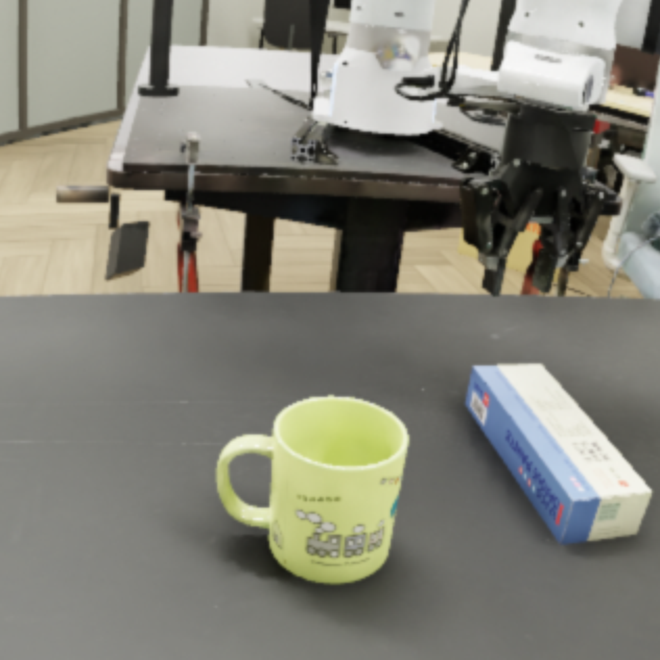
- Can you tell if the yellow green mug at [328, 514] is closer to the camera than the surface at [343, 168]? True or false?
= true
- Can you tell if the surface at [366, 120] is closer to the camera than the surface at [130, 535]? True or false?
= false
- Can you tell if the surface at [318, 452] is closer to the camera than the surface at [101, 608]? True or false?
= false
